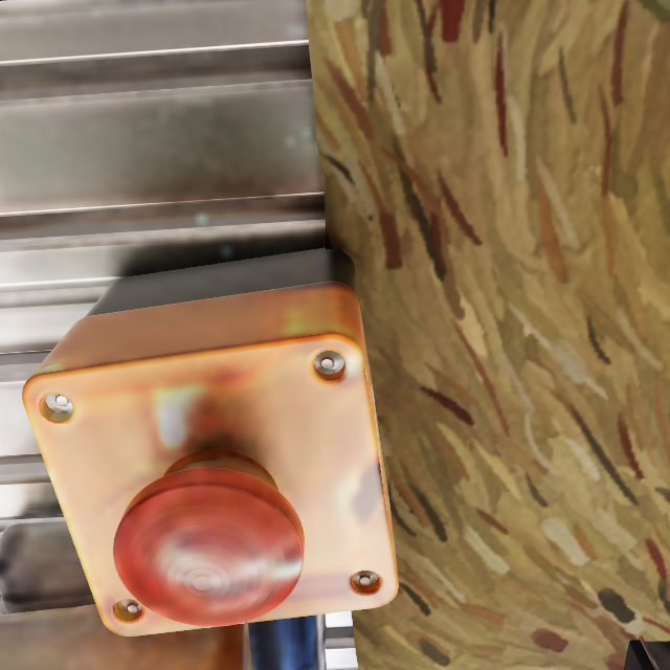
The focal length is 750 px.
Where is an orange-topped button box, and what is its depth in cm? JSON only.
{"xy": [171, 433], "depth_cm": 16.6}
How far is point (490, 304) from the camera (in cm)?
22.1
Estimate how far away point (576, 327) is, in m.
0.224
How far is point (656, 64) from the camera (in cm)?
19.4
